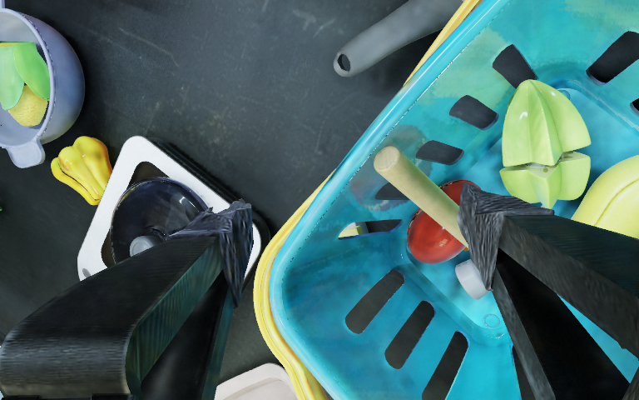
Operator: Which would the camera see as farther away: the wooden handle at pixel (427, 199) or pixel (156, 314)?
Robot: the wooden handle at pixel (427, 199)
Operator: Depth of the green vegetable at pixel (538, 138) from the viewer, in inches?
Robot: 11.0 in
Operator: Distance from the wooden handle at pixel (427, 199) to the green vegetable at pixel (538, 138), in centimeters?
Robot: 8.4 cm
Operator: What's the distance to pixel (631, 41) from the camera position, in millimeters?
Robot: 294 mm
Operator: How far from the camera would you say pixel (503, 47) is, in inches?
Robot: 9.3 in
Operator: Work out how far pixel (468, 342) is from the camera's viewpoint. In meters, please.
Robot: 0.349 m
